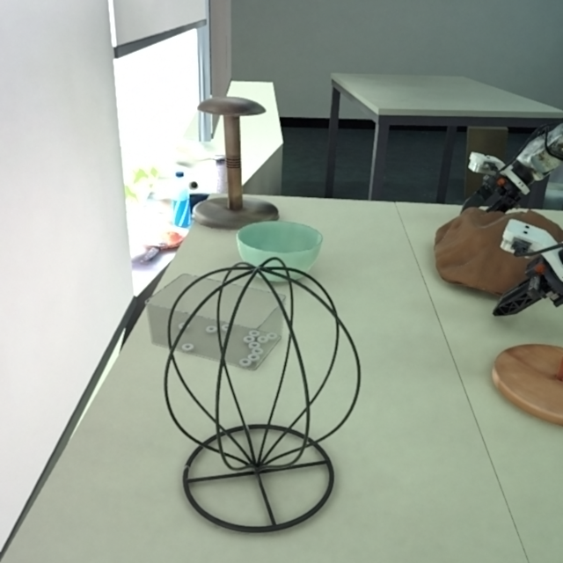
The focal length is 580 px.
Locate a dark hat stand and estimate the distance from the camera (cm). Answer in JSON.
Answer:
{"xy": [252, 211], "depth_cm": 111.8}

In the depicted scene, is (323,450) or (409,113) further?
(409,113)

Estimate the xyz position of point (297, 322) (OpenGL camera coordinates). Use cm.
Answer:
(2.2, -5.4, -77.2)

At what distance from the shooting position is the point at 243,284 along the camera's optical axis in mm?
868

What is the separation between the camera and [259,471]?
51.9 centimetres

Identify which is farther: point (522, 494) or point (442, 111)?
point (442, 111)

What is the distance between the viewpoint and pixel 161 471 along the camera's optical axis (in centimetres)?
52.2

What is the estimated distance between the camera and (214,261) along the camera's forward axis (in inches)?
36.97

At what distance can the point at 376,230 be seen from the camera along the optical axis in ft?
3.575

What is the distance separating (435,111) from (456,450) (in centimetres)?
205.1

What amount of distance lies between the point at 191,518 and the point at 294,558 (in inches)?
3.57

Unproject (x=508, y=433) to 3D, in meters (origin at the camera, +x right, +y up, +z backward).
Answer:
(0.227, -0.152, -0.585)

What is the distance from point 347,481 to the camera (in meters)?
0.519

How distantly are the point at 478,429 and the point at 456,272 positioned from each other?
0.333 metres

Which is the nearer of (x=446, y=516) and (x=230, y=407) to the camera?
(x=446, y=516)

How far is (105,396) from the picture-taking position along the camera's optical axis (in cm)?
61.7

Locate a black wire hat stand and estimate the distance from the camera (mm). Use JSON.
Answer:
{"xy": [256, 468], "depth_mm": 511}

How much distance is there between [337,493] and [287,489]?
1.72 inches

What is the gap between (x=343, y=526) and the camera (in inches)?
18.69
